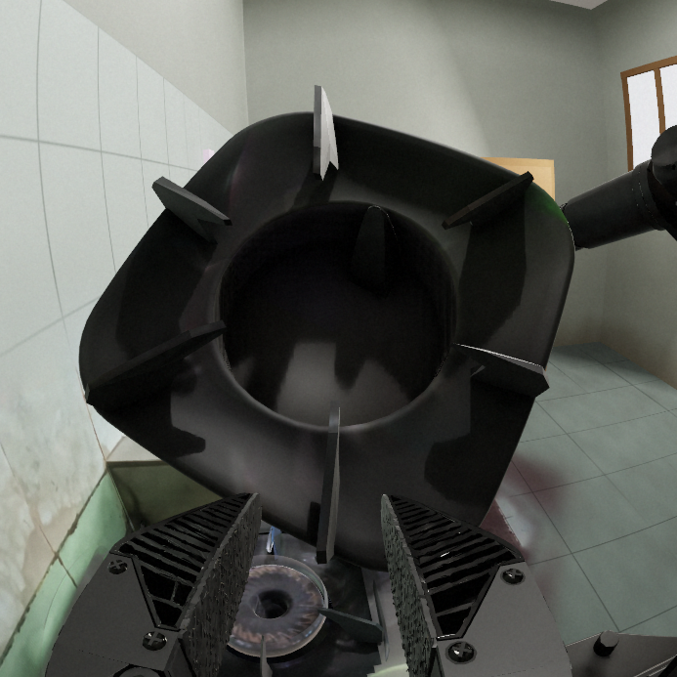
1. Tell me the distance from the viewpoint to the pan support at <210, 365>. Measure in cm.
21.1
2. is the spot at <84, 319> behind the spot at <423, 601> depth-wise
yes
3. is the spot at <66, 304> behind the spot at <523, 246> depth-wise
yes
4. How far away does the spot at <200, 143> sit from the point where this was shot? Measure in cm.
135.8
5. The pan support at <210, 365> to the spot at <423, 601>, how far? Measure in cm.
16.4
